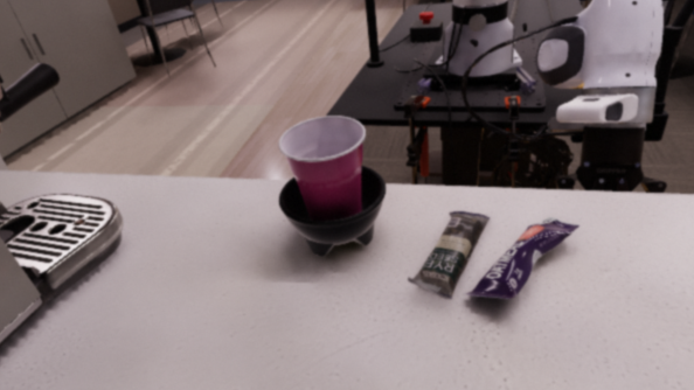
**Question:** Estimate depth: the rye seed snack bar located at (462, 230).
**Answer:** 50.5cm

**Question:** I want to know how far the rye seed snack bar located at (462, 230) is from the black bowl located at (361, 225).
**Answer:** 11.3cm

**Question:** What is the distance between the camera and the black bowl located at (361, 225)?
**Answer:** 49.0cm

**Question:** What is the distance between the camera and the pink plastic cup located at (330, 168)?
**Answer:** 45.4cm

**Question:** Now find how far the purple snack bar located at (509, 280) is from the pink plastic cup located at (330, 168).
**Answer:** 20.0cm

**Question:** Let me know the depth of the surface at (555, 381).
**Answer:** 36.7cm

